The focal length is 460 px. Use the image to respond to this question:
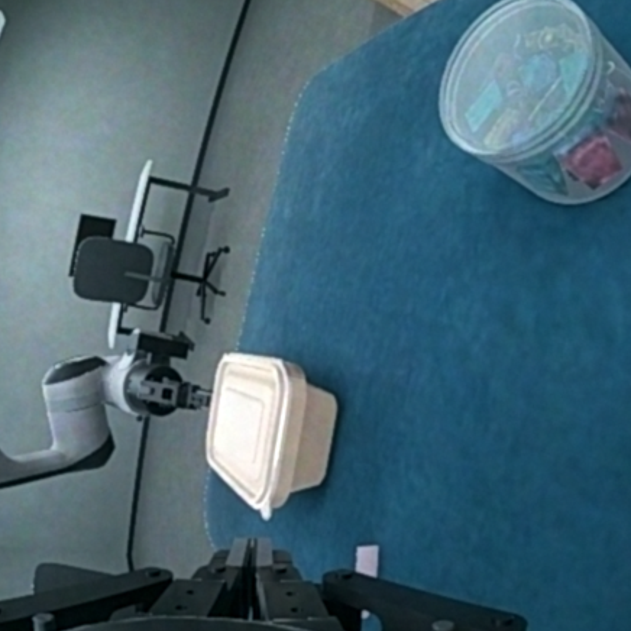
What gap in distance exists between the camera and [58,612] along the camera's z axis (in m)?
0.07

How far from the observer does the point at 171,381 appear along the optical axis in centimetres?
58.8

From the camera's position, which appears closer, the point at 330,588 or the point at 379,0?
the point at 330,588

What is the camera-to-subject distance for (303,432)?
37.0 centimetres

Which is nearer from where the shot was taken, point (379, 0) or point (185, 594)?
point (185, 594)

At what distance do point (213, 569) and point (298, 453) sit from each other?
10.27 inches

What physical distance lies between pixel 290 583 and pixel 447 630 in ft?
0.12

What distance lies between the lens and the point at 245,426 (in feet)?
1.32

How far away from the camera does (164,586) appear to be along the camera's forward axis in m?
0.10

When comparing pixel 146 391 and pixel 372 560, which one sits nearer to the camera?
pixel 372 560

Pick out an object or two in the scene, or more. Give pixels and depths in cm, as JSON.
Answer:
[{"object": "beige food container", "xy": [307, 421], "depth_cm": 37.3}]

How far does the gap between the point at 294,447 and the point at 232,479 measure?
0.315 feet

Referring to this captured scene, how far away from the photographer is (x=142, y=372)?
0.62 metres

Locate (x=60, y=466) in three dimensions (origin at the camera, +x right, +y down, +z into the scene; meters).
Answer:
(-0.381, 0.215, 0.587)

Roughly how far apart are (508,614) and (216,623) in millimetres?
75

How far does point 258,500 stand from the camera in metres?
0.35

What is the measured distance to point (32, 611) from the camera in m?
0.07

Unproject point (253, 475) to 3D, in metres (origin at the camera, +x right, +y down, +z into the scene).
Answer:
(-0.051, 0.134, 0.369)
